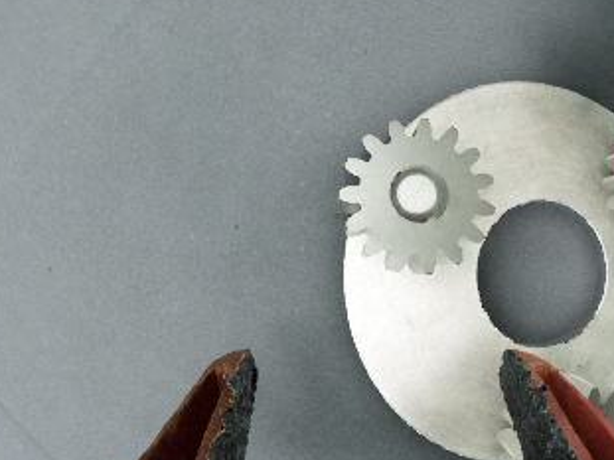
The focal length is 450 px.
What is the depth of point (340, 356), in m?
0.148
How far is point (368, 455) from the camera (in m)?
0.148
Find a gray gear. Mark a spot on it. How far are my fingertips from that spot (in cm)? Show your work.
Where the fingertips would meet: pixel (381, 375), depth ~ 10.2 cm
Gray gear: pixel (425, 243), depth ~ 11.4 cm
Forward = object depth - fingertip depth = 11.4 - 10.2 = 1.2 cm
Right of the fingertips ~ 1.2 cm
Down from the fingertips ~ -3.1 cm
Straight-line distance = sqrt(forward**2 + right**2 + down**2) = sqrt(1.2**2 + 1.2**2 + (-3.1)**2) = 3.5 cm
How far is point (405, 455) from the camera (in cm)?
14.8
